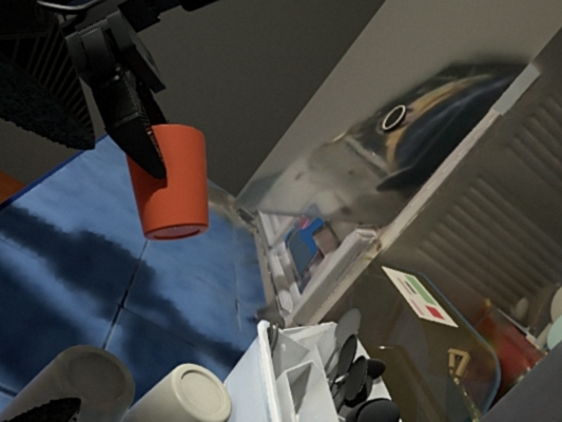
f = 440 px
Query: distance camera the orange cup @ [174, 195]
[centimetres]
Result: Approx. 35.0 centimetres
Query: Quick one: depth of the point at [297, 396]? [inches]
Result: Approx. 22.5 inches
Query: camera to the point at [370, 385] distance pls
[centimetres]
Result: Approx. 49.1 centimetres
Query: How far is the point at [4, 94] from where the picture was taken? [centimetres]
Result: Approx. 13.3 centimetres
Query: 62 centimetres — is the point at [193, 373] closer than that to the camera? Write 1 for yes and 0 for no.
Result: 1
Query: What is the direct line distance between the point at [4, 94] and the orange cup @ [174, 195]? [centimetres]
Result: Approx. 21.7 centimetres
